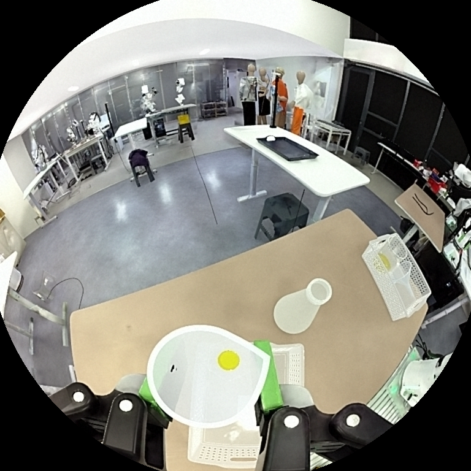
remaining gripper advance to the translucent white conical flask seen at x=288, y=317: 23 cm
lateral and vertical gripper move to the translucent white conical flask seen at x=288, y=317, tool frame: 12 cm right, 14 cm down
